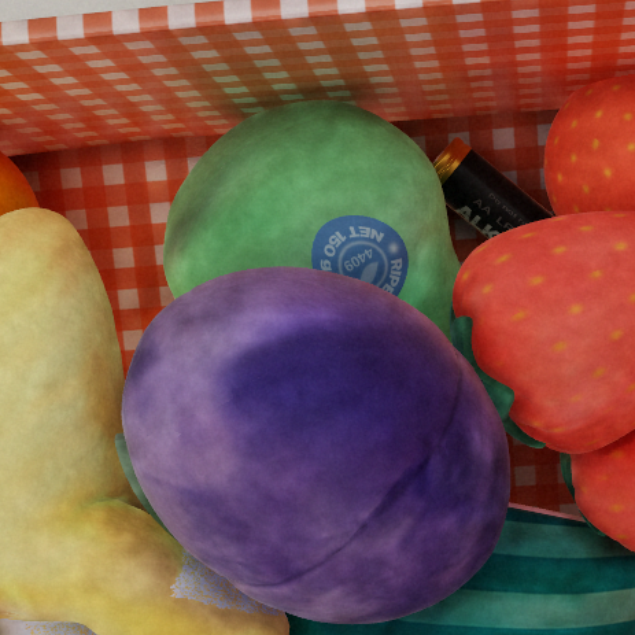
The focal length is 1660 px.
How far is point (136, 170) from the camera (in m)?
0.412
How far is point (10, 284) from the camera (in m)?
0.341
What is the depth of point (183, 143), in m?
0.409
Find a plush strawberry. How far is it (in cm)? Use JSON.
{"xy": [525, 313], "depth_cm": 32.8}
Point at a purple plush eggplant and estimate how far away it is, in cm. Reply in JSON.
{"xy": [364, 399], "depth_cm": 30.2}
